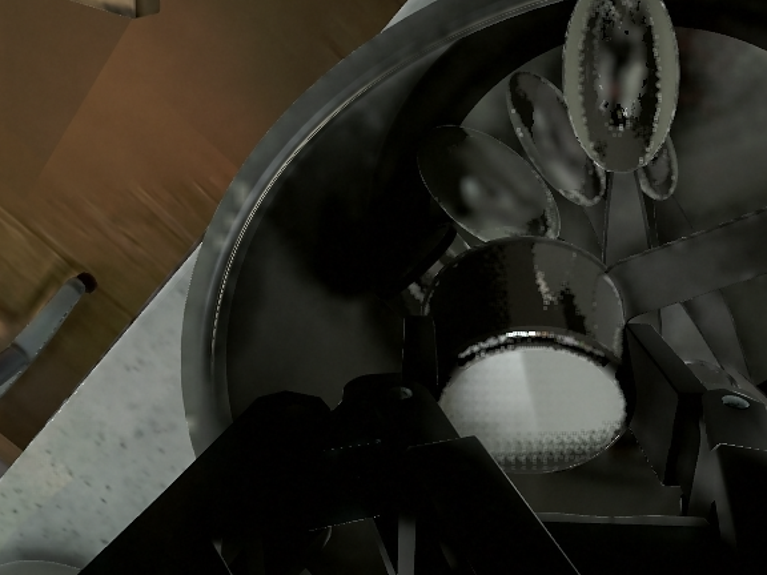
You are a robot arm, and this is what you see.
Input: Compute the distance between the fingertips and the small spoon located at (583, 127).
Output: 6.2 centimeters
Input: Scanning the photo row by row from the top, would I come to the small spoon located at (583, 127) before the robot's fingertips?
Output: yes
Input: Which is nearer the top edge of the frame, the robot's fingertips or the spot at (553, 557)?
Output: the robot's fingertips
